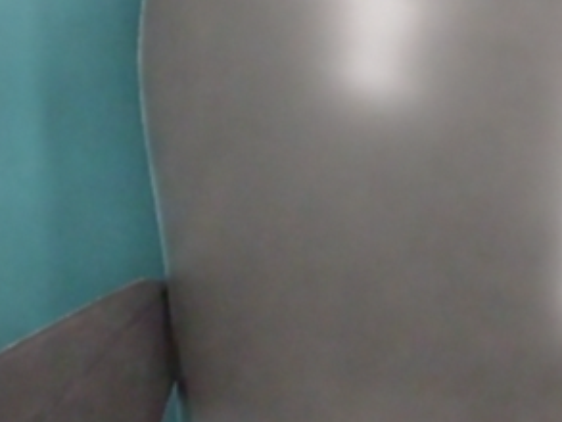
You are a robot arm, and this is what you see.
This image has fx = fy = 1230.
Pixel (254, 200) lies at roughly 11.7 centimetres from the camera.
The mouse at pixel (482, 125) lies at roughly 11.0 centimetres from the camera.
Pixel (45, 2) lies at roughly 14.9 centimetres from the camera.
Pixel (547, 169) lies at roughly 11.0 centimetres from the camera.
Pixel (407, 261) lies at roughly 11.3 centimetres from the camera.
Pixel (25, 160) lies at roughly 15.6 centimetres from the camera.
